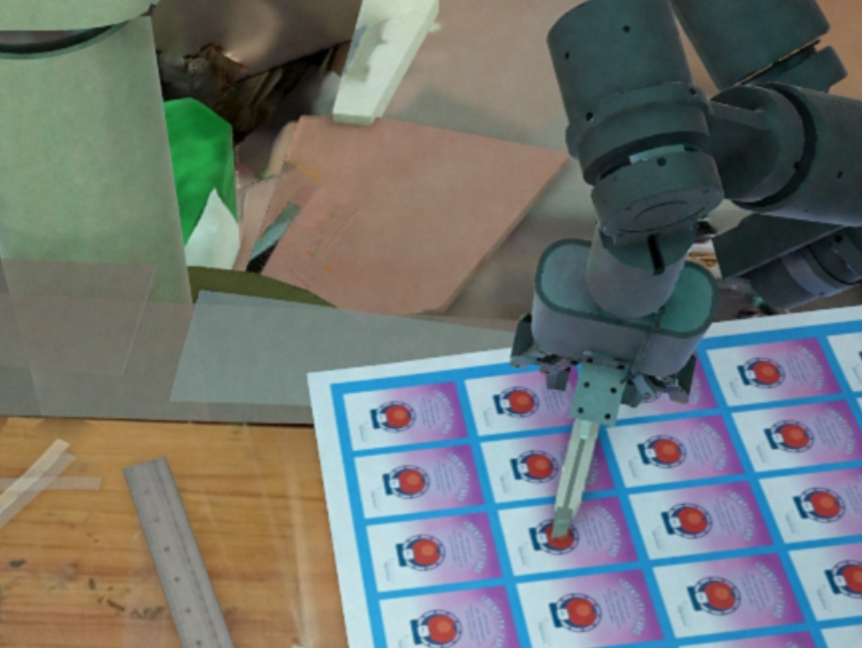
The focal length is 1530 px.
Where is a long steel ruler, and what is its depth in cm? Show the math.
Position in the image: (164, 510)
Edges: (168, 607), (214, 591)
Apparent span = √((214 - 168)² + (607 - 591)²) = 49 px
Actual span ≈ 3.1 cm
Depth = focal length · actual span / apparent span = 1530 · 3.1 / 49 = 96.8 cm
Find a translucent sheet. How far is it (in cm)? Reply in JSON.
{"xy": [4, 311], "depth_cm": 115.2}
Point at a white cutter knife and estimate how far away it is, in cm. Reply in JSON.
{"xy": [574, 464], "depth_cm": 99.8}
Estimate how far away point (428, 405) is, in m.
1.057
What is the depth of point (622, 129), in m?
0.686
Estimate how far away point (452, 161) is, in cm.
243.1
